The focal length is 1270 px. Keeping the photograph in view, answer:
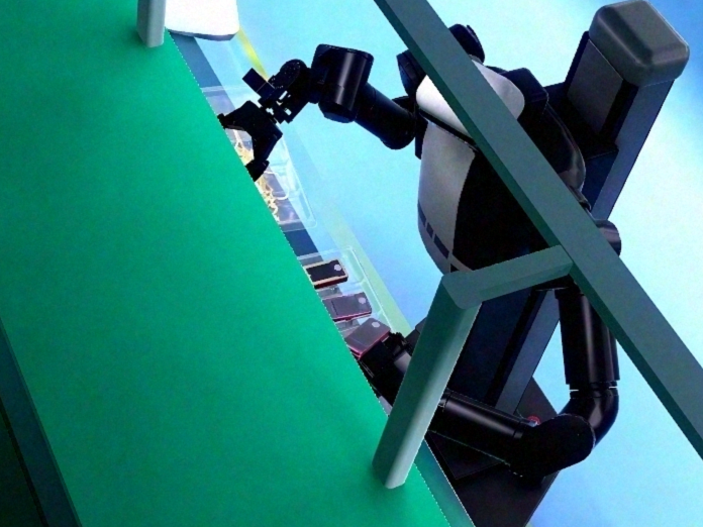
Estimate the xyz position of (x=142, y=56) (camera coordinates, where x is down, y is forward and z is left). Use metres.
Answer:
(-0.366, 2.236, 0.368)

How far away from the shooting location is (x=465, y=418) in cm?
202.3

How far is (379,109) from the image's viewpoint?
2411 millimetres

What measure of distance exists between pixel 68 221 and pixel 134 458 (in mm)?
438

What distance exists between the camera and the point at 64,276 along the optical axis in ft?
6.248

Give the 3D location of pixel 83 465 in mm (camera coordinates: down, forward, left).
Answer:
(274, 1708, 363)

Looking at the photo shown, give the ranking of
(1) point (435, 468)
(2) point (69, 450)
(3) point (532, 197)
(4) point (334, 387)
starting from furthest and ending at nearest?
(1) point (435, 468) > (4) point (334, 387) > (2) point (69, 450) > (3) point (532, 197)

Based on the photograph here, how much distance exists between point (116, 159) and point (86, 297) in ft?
0.949

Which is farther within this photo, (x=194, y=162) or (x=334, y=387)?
(x=194, y=162)

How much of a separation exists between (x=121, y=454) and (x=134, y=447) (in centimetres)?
2.1

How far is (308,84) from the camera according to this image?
236.8 cm

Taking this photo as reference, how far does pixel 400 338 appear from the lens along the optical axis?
209.8 centimetres

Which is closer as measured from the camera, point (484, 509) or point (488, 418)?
point (488, 418)

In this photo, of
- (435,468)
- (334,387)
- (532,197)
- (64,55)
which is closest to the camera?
(532,197)

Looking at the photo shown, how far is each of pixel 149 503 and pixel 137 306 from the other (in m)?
0.330

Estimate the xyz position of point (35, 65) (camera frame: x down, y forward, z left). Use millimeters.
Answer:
(-342, 2179, 544)

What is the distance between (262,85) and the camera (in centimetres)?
228.9

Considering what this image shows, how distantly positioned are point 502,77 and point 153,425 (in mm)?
746

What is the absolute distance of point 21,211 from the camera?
6.464ft

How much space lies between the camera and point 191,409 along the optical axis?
179.3cm

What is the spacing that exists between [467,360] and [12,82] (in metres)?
1.175

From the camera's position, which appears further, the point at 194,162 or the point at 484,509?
the point at 484,509

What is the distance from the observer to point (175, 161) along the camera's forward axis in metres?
2.090
